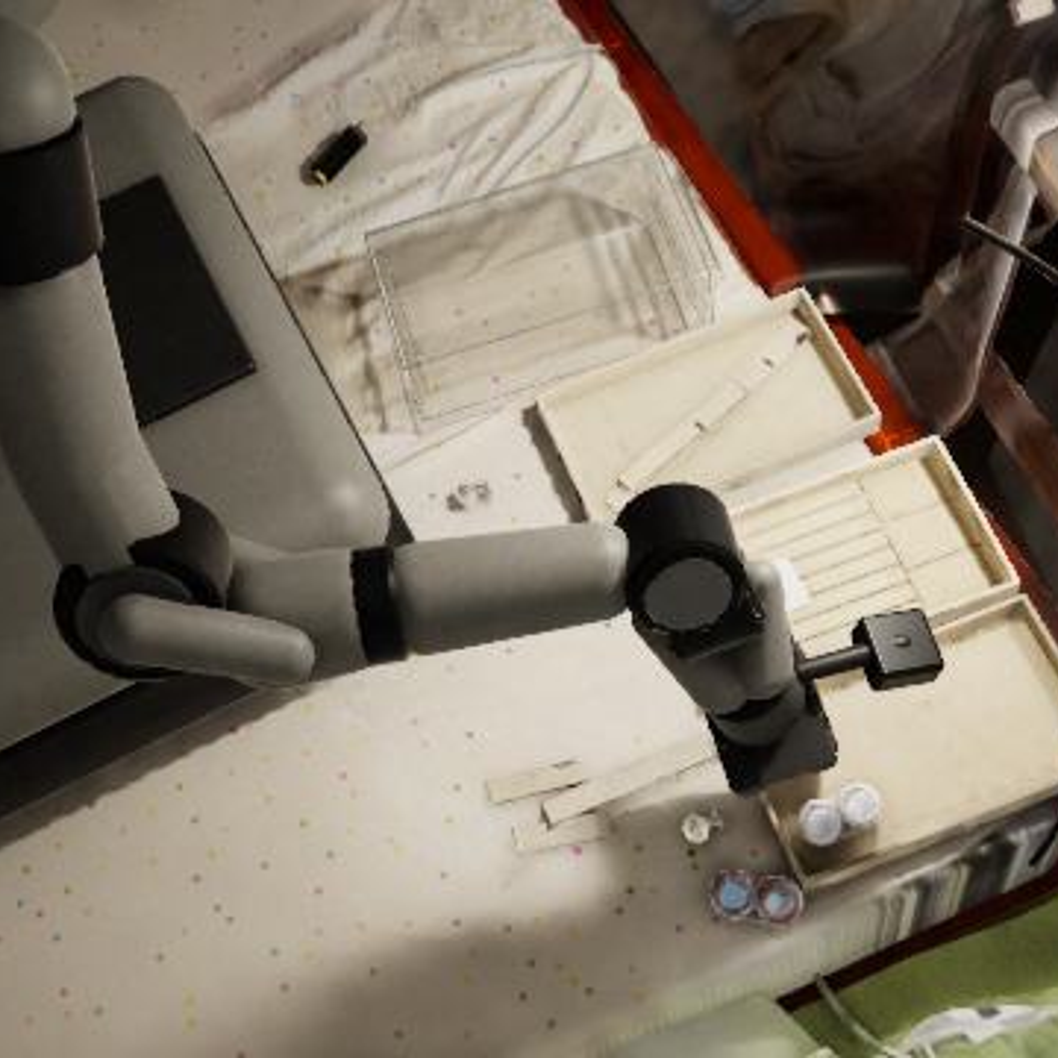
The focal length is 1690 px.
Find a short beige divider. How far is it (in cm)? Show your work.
Pixel: (545, 783)
Edges: (488, 793), (584, 769)
Size in pixels = sqrt((584 - 488)^2 + (793 - 769)^2) = 99 px
Real size ≈ 6.8 cm
Depth = focal length * real size / size in pixels = 1690 * 6.8 / 99 = 116.1 cm
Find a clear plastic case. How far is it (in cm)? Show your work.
Pixel: (536, 318)
Edges: (390, 328), (693, 232)
Size in pixels = sqrt((693 - 390)^2 + (328 - 232)^2) = 318 px
Real size ≈ 23.9 cm
Depth = focal length * real size / size in pixels = 1690 * 23.9 / 318 = 127.0 cm
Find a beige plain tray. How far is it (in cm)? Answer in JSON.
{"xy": [618, 424], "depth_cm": 129.1}
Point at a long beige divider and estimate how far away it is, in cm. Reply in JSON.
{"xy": [756, 368], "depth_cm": 128.8}
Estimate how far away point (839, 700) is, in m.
1.155
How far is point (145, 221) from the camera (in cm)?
120.9
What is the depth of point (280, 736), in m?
1.223
